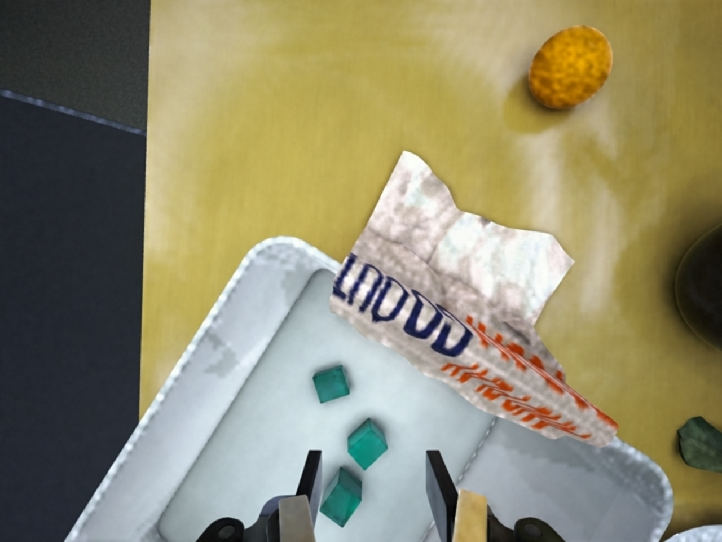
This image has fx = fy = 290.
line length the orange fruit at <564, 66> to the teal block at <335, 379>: 39.4 cm
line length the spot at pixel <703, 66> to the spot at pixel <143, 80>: 193.5 cm
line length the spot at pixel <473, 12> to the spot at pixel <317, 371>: 45.8 cm
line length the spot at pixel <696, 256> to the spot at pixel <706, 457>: 21.0 cm
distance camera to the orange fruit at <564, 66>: 28.1 cm
